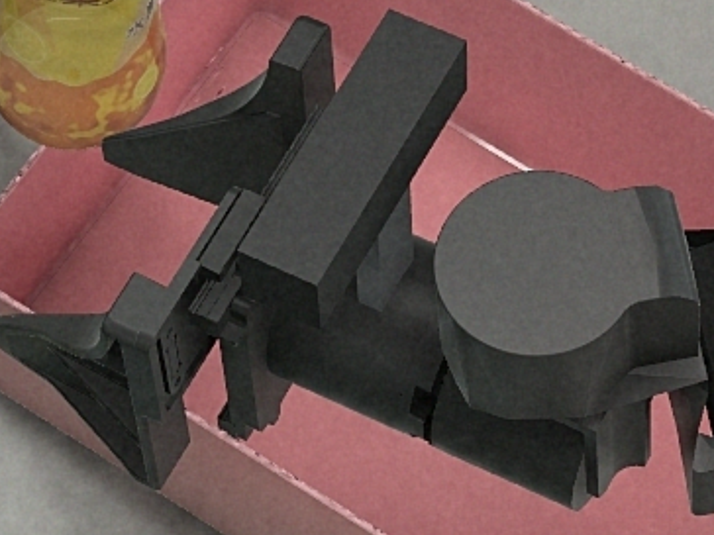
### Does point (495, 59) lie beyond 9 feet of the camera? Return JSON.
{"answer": false}

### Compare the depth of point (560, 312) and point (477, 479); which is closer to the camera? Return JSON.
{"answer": "point (560, 312)"}

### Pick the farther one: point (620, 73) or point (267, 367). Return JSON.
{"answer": "point (620, 73)"}

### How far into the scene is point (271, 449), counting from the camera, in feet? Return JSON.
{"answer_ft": 4}

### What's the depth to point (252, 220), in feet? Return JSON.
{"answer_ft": 3}

